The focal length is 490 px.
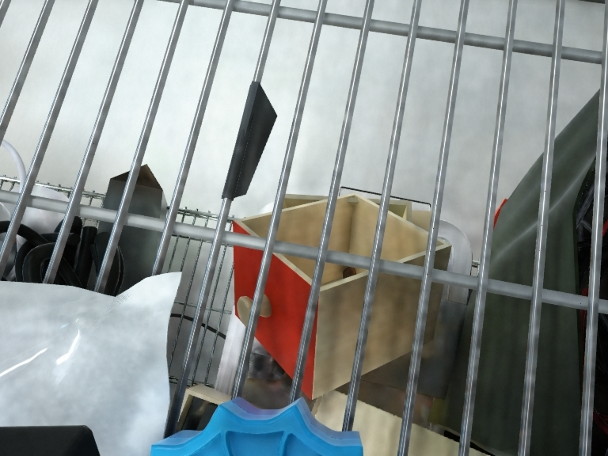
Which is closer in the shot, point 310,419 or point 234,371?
point 310,419

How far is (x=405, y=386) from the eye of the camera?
0.48 metres

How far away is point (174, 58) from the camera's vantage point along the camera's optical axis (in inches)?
40.20

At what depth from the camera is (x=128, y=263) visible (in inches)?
28.02

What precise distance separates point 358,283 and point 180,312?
63.4 centimetres

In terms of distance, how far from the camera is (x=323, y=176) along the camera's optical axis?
0.94m

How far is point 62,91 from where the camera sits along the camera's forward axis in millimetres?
211

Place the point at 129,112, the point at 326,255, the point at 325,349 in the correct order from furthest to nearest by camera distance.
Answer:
the point at 129,112
the point at 325,349
the point at 326,255

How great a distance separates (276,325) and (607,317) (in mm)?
249

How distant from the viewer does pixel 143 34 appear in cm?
104.1

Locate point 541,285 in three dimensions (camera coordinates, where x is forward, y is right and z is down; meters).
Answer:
(0.176, 0.086, 0.021)

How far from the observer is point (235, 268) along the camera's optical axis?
402 millimetres

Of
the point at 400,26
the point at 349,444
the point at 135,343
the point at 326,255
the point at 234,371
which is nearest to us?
the point at 349,444

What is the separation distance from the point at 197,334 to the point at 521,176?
0.86m

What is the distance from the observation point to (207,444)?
0.14m

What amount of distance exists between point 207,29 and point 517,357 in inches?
36.56

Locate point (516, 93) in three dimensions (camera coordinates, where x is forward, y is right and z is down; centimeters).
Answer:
(95.1, 41.6, -26.2)

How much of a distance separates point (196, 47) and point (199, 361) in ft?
2.05

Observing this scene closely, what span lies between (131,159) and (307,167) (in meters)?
0.34

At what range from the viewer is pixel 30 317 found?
0.17 metres

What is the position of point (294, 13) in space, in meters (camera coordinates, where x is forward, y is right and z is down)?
(0.218, -0.004, -0.095)

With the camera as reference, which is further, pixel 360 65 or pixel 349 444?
pixel 360 65

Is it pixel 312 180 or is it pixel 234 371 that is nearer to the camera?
pixel 234 371
